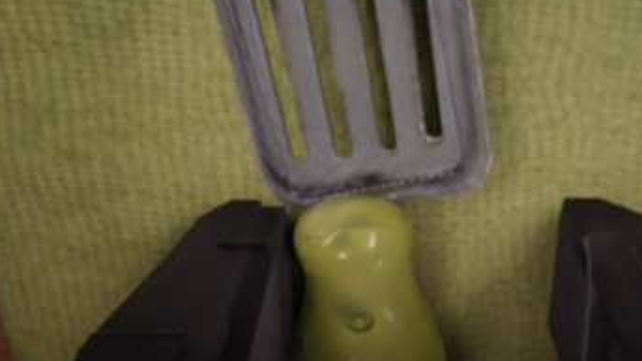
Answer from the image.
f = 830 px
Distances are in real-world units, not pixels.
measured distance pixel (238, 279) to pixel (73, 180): 3.1 centimetres
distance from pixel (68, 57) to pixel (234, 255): 3.4 centimetres
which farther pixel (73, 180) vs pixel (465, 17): Pixel (73, 180)
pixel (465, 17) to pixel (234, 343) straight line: 4.7 centimetres
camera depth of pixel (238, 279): 10.5 centimetres
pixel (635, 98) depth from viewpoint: 10.7 centimetres
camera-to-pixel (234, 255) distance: 11.0 centimetres
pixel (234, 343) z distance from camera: 9.5 centimetres
